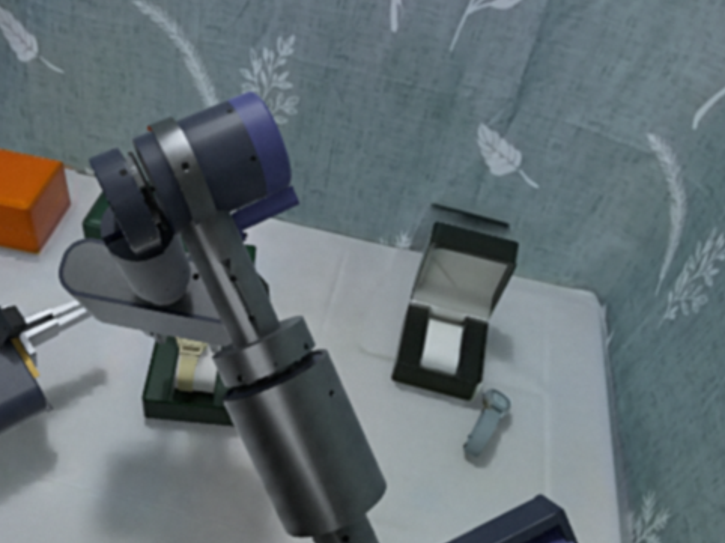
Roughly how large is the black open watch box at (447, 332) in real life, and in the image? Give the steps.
Real size ≈ 19.5 cm
Edge pixels: (431, 391), (477, 231)
Size in pixels = sqrt((477 - 431)^2 + (391 - 231)^2) = 166 px
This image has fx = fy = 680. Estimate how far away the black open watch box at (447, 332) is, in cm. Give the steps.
Distance = focal length * real size / size in pixels = 680 * 19.5 / 166 = 79.9 cm
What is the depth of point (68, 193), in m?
0.921
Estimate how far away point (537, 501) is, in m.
0.466
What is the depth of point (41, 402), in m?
0.646
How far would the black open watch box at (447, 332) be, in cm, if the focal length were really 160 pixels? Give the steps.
Distance = focal length * real size / size in pixels = 160 * 19.5 / 166 = 18.8 cm
